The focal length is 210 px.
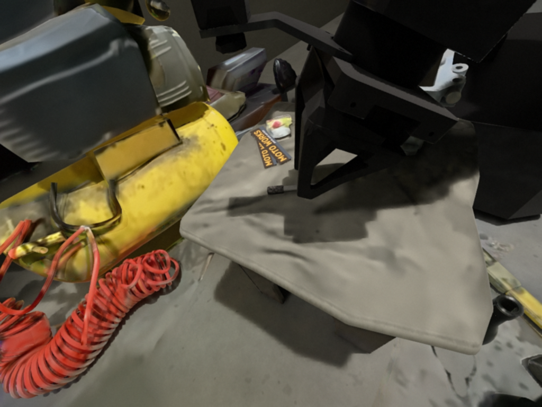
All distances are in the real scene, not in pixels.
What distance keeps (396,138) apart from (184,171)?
1.567 ft

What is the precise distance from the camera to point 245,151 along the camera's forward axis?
0.316m

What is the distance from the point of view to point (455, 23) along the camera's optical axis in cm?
8.2

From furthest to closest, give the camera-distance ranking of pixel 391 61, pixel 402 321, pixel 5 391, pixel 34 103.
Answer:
pixel 5 391 > pixel 34 103 > pixel 402 321 > pixel 391 61

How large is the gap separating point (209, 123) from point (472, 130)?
50.1 cm

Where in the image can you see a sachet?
(278,123)

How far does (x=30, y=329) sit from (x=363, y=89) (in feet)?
2.482

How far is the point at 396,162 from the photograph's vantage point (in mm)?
130

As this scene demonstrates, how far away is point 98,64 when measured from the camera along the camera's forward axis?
1.106 feet

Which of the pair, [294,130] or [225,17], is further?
[294,130]

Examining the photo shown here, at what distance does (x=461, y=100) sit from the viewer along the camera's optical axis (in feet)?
1.429

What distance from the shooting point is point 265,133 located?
33.1 cm

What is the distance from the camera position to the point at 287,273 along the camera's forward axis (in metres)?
0.187

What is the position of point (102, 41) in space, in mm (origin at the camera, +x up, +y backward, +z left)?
(253, -325, 263)

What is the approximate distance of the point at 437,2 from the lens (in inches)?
3.05

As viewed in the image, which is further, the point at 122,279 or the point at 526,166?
the point at 122,279

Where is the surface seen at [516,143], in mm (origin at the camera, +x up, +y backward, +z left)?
(106, -372, -439)

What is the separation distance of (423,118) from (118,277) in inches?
24.97
